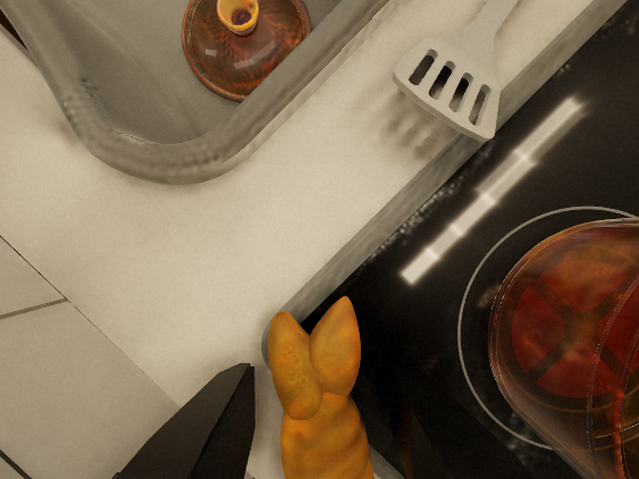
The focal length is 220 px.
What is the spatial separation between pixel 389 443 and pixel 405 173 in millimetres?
101

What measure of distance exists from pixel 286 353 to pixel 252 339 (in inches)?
0.75

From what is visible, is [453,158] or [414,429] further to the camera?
[453,158]

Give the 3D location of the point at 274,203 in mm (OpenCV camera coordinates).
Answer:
(-17, -13, 84)

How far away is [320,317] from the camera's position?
0.081 meters

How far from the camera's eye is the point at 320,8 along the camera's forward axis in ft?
0.481

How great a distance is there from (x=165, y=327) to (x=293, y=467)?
6.5cm

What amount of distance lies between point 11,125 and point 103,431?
112mm

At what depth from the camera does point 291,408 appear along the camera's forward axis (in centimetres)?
7.1

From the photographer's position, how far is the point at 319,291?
8.0 cm

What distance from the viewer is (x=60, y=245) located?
8.3 centimetres

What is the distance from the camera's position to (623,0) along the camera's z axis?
0.080m

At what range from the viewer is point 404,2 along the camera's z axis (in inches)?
3.28

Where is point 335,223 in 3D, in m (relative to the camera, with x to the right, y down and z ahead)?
(0.006, -0.006, 0.084)

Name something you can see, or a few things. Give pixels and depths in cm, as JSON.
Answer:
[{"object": "grey spatula", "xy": [478, 49], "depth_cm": 8.1}, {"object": "orange toy", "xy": [333, 453], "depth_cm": 6.9}]

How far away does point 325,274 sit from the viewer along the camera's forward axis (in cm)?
8.1

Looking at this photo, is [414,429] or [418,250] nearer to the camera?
[414,429]
